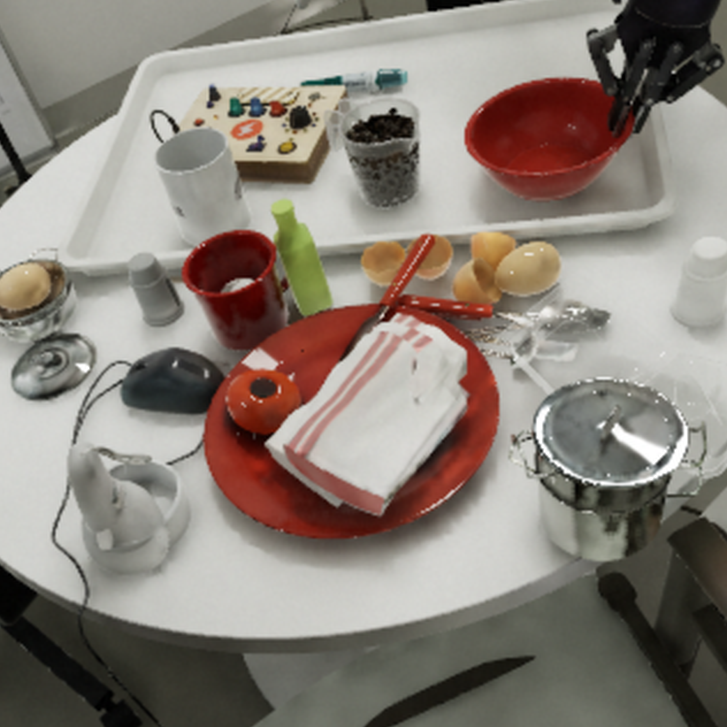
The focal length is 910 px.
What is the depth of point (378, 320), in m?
0.833
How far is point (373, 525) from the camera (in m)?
0.703
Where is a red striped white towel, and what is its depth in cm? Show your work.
Pixel: (399, 396)
Opposite edges: (321, 487), (446, 335)
Apparent size = sqrt((446 - 321)**2 + (487 - 335)**2) = 197 px
True size ~ 16.2 cm
Distance from the camera = focal length * true size / apparent size = 910 * 16.2 / 197 = 74.8 cm
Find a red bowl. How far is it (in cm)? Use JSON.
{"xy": [569, 118], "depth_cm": 95.2}
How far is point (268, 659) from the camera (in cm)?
147.8
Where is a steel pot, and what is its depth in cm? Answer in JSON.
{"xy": [606, 527], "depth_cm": 63.0}
